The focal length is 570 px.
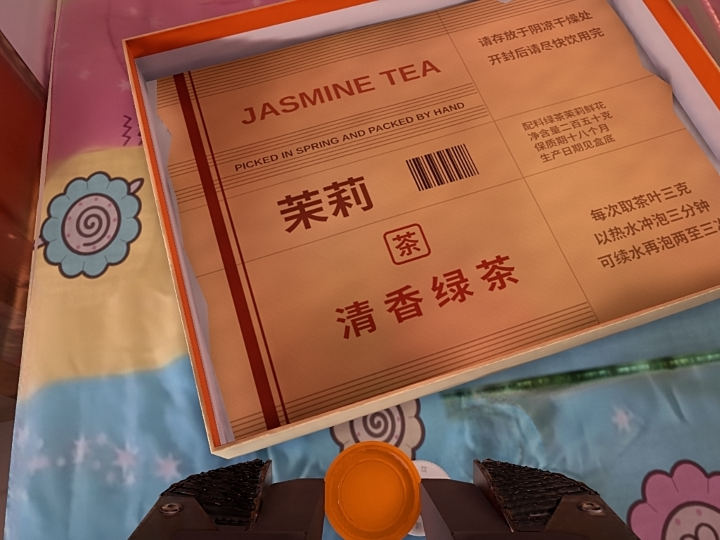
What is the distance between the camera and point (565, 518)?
0.123 m

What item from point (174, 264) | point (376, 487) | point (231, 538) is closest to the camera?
point (231, 538)

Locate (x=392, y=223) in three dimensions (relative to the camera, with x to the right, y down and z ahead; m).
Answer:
(0.017, -0.024, 0.302)

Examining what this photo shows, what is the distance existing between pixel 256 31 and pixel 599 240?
0.227 m

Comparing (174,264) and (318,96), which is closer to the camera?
(174,264)

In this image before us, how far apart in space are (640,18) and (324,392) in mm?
294

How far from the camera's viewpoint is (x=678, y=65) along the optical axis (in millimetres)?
330

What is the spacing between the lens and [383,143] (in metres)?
0.323

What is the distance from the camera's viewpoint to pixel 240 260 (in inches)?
11.58

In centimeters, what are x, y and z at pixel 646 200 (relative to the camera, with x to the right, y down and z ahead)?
(15.5, -3.7, 30.8)

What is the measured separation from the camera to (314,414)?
263 mm

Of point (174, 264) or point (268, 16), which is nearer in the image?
point (174, 264)

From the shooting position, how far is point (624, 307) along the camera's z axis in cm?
28.4

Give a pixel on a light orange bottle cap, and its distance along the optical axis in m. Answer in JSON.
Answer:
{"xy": [380, 496], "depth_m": 0.184}

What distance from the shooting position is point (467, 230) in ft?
0.987

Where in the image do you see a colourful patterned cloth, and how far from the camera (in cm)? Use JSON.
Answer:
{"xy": [41, 191], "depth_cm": 31.9}

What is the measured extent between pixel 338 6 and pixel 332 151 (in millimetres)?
91

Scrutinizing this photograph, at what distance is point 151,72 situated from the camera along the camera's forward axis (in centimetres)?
33.6

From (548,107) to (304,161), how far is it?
0.146m
